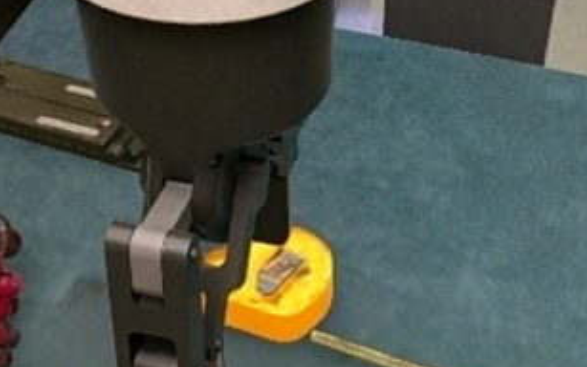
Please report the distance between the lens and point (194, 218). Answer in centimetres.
around 34.1cm
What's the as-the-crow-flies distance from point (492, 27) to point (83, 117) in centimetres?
around 36.2cm
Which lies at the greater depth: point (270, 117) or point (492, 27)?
point (492, 27)
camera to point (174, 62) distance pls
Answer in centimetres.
around 31.0cm
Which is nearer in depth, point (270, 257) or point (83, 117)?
point (270, 257)
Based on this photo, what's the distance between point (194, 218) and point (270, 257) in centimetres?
around 29.8cm
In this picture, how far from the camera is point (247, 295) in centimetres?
around 61.5cm
